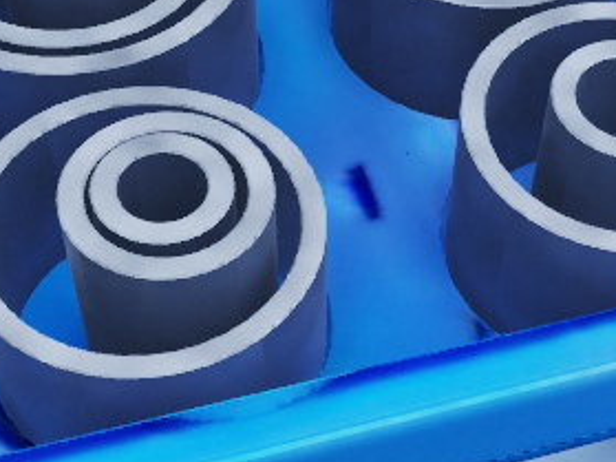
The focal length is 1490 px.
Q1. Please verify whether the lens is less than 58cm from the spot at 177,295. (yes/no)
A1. Yes.

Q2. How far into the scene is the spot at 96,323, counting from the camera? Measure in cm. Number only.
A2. 32.7

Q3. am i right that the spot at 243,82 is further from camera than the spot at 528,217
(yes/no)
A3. Yes.

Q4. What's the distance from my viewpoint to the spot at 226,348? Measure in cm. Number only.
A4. 30.7

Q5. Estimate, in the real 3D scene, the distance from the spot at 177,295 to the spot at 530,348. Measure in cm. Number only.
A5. 7.7

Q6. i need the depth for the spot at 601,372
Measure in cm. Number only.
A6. 31.9

